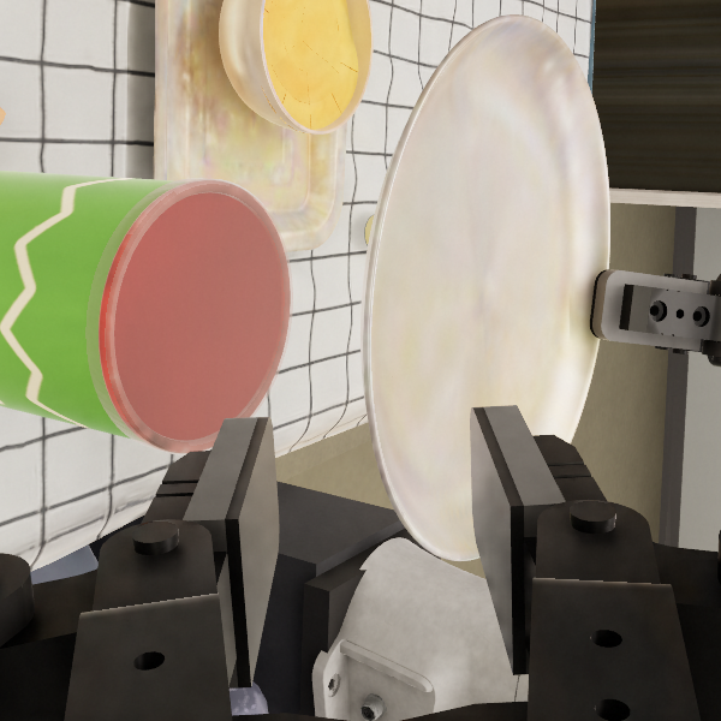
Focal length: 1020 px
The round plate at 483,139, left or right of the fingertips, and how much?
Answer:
3.0 centimetres to the right
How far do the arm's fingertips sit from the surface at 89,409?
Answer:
about 11.1 centimetres
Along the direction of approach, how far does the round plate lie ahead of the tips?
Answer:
about 12.1 centimetres
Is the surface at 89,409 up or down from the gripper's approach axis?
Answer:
down
